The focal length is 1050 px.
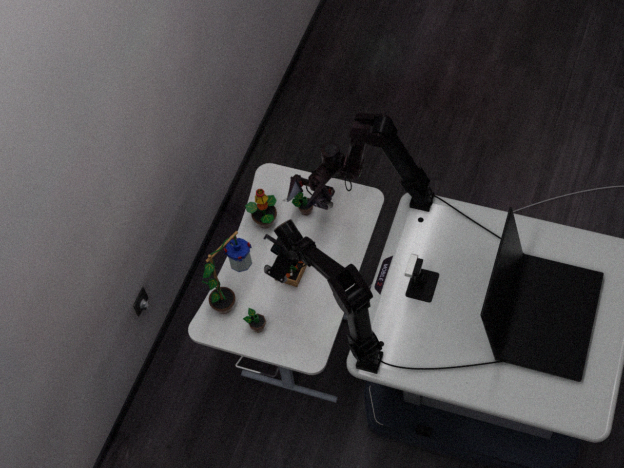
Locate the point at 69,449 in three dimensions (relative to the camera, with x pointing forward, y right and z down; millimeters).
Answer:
(3549, -819, 730)

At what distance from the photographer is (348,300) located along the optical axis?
2.842 metres

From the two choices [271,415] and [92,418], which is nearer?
[92,418]

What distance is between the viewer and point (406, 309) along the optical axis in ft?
10.704

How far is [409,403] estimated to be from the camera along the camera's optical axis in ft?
12.299

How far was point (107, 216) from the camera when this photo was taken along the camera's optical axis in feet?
10.968

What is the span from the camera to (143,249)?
369.1 cm

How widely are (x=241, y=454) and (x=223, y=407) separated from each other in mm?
200

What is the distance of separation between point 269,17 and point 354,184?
103.8cm

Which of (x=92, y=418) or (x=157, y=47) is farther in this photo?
(x=92, y=418)

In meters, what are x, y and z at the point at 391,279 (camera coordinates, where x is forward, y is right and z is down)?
(3.323, 0.251, 0.143)

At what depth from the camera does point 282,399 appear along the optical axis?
12.913 feet

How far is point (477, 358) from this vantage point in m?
3.160

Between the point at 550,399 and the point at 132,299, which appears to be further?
the point at 132,299

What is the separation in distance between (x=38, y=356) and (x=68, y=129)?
701 mm

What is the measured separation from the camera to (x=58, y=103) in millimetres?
2852

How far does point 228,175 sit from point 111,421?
3.693 ft
